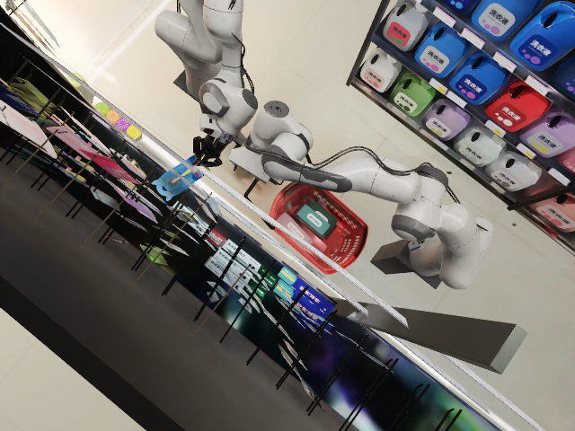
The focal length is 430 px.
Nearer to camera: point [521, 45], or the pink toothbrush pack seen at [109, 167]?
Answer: The pink toothbrush pack seen at [109, 167].
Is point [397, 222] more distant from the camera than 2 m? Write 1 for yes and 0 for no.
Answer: 0
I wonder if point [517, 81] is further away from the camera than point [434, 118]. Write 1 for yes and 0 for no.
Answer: 0
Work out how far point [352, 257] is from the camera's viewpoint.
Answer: 2.05 m.
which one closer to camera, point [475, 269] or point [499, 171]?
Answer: Point [475, 269].
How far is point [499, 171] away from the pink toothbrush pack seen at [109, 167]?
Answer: 2.05 m.
